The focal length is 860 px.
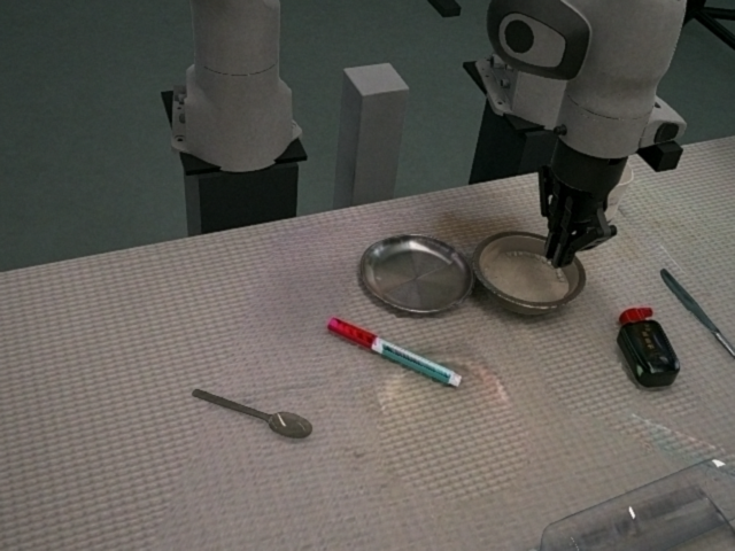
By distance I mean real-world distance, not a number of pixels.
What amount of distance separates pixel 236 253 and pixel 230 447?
28.5 centimetres

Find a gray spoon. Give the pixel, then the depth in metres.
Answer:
[292,423], 0.868 metres

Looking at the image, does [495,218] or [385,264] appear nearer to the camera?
[385,264]

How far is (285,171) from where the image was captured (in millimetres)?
1193

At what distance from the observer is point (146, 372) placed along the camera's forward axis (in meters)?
0.901

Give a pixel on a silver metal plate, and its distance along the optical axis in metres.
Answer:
[427,281], 1.040 metres

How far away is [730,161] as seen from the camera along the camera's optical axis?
1.295 metres

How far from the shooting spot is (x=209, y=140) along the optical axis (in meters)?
1.151

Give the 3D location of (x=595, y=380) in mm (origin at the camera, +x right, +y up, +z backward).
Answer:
(253, -117, -949)

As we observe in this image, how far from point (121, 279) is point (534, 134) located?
0.661 m

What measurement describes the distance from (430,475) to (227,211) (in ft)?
1.751

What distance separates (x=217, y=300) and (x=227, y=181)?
244 mm

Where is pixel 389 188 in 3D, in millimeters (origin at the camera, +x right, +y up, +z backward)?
(38, 146, -1439)

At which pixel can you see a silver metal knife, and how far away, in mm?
[679,289], 1069 mm

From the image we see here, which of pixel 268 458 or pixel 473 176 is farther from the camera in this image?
pixel 473 176

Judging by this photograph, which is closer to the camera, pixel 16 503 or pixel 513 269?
pixel 16 503

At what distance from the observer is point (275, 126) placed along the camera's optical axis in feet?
3.830

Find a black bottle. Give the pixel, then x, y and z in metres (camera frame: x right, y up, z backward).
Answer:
(650, 341), at (0.315, -0.074, -0.953)

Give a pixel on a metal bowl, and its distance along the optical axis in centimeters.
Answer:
[482,258], 104.0 centimeters

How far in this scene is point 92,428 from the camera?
0.844 m

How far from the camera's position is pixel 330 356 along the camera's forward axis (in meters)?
0.940

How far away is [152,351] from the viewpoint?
922mm
